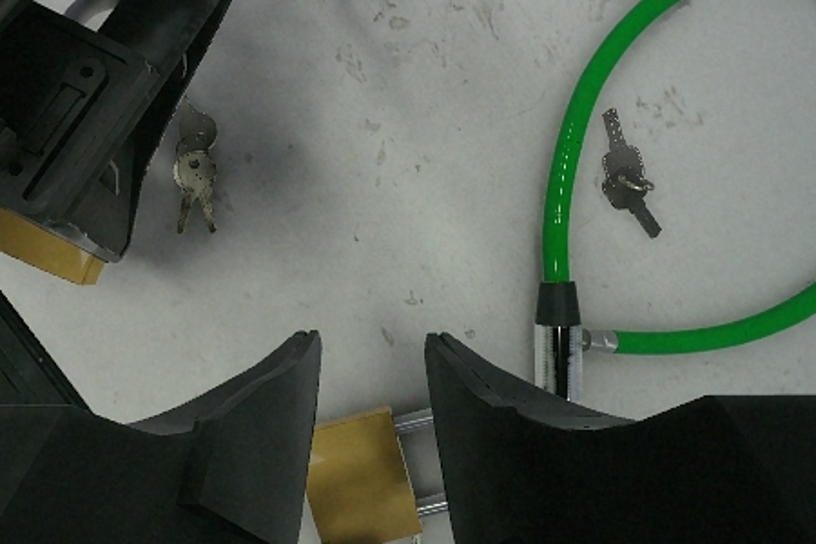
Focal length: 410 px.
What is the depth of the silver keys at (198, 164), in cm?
22.1
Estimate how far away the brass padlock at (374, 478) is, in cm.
21.6
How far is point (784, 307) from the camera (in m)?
0.218
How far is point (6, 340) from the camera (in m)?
0.229
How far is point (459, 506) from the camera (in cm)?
10.5
